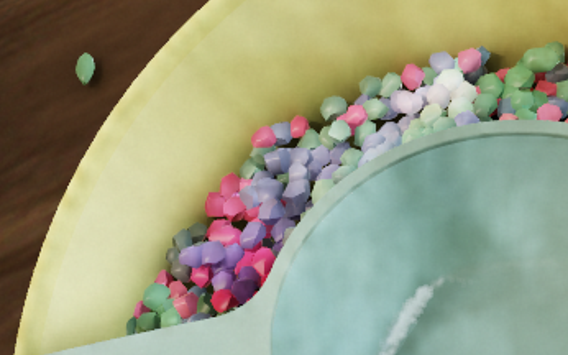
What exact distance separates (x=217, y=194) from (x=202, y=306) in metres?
0.023

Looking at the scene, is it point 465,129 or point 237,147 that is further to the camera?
point 237,147

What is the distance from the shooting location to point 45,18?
369mm

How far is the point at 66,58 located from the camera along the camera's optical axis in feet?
1.178

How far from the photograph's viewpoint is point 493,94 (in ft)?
0.835

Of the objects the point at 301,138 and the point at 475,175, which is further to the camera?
the point at 301,138

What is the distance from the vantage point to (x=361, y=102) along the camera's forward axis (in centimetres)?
26.2

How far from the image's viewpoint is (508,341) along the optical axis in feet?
0.802

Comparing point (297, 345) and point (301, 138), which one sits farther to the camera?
point (301, 138)

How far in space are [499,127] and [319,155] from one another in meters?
0.040

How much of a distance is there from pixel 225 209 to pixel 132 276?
22 mm

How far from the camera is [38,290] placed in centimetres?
23.8

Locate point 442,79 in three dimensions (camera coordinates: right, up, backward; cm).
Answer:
(3.0, 1.9, -25.8)

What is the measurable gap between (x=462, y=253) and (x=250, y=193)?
1.63 inches

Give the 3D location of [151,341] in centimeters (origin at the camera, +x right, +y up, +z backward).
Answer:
(-2.2, -2.7, -22.3)

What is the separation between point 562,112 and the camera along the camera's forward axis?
252 mm

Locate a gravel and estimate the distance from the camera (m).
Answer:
[445,87], 0.257 m

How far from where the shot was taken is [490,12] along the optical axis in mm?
257
